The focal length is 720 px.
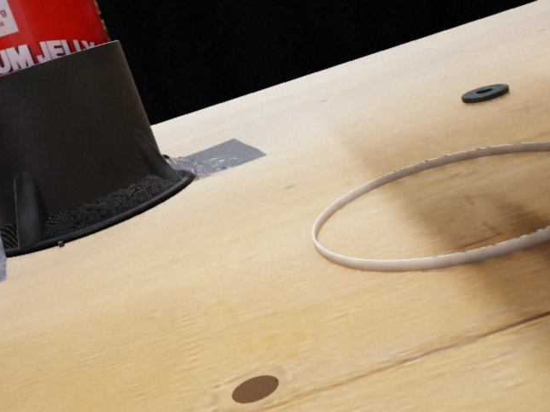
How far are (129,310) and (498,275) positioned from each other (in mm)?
96

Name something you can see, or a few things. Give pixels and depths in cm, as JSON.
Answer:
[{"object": "black round holder", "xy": [22, 142], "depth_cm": 28.1}, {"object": "washer", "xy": [486, 95], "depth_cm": 28.8}, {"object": "elastic band", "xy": [397, 266], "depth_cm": 15.9}]

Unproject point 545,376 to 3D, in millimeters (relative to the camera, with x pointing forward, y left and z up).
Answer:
(109, -41, -26)

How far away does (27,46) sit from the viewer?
0.909 ft

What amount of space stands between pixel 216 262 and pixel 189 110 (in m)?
0.677

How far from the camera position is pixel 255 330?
0.505ft

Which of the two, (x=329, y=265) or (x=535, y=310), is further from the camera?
(x=329, y=265)

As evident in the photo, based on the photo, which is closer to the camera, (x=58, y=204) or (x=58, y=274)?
(x=58, y=274)

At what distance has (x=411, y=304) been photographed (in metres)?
0.144

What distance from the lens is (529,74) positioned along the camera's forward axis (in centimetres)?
31.6

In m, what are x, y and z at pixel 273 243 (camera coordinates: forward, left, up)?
(0.205, 0.000, -0.011)

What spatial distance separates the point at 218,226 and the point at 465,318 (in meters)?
0.120

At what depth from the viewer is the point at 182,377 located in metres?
0.144

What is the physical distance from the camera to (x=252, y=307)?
166mm

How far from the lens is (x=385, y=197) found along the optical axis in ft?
0.699

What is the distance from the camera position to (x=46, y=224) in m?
0.287

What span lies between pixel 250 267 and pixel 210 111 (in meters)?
0.354

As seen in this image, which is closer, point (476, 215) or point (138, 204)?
point (476, 215)
